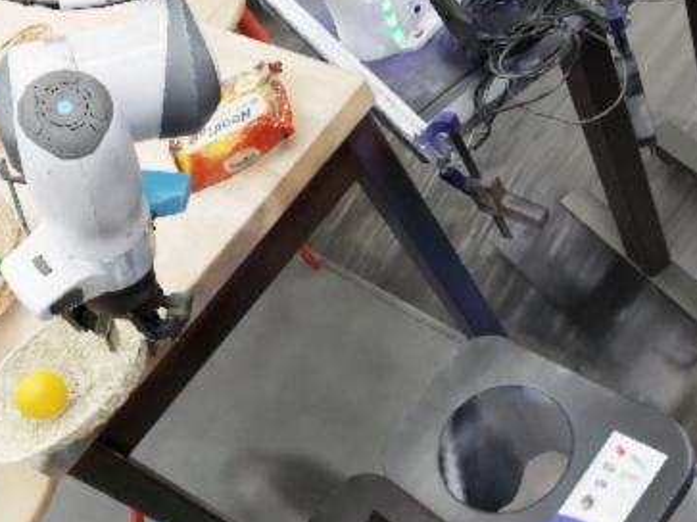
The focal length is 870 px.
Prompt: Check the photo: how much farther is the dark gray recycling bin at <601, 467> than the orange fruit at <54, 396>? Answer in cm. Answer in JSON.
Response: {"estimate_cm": 20.0}

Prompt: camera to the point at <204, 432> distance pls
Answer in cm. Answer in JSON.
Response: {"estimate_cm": 220.5}

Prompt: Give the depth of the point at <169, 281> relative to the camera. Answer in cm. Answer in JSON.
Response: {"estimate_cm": 101.2}

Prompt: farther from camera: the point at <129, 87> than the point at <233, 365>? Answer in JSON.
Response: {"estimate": false}

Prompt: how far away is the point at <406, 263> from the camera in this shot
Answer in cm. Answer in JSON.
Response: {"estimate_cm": 221.9}

